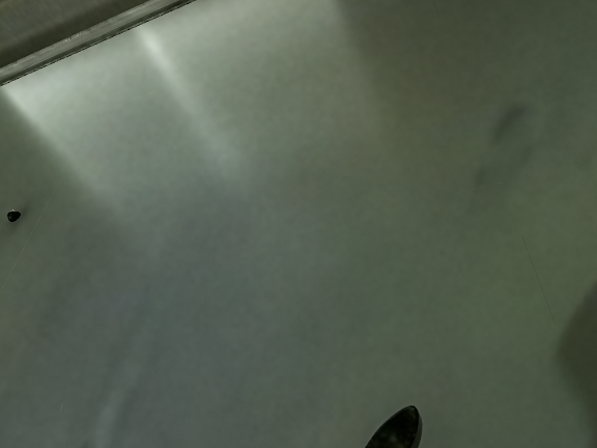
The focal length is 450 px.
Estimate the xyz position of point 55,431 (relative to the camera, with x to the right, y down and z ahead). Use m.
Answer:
(-0.163, 0.141, 0.297)

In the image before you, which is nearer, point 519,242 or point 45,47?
point 519,242

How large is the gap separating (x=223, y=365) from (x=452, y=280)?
0.150 meters

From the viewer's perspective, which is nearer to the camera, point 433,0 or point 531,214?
point 531,214

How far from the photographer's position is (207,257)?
0.355m

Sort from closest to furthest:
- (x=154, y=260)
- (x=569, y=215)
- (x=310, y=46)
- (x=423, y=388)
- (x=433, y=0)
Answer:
(x=423, y=388)
(x=569, y=215)
(x=154, y=260)
(x=433, y=0)
(x=310, y=46)

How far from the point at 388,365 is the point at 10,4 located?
41.17 inches

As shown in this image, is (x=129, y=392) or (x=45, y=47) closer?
(x=129, y=392)

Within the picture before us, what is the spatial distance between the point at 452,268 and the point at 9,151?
664 millimetres

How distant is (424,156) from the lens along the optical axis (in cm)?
33.7

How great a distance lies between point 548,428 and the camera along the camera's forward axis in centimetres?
18.9

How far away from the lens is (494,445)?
193 mm

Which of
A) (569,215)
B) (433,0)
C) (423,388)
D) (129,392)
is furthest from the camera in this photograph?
(433,0)

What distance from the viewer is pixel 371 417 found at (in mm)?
223

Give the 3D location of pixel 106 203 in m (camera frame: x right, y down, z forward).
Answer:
(-0.195, -0.018, 0.472)

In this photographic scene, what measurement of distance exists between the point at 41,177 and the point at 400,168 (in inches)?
17.99

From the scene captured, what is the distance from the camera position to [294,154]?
0.402m

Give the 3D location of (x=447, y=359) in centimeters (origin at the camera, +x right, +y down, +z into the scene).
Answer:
(7.8, 7.1, 22.8)

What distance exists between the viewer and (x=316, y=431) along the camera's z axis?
0.228 m

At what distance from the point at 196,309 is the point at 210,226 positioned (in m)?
0.082

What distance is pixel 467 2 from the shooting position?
45.8 centimetres

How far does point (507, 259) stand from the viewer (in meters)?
0.253

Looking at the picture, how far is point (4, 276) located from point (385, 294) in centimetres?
39.0
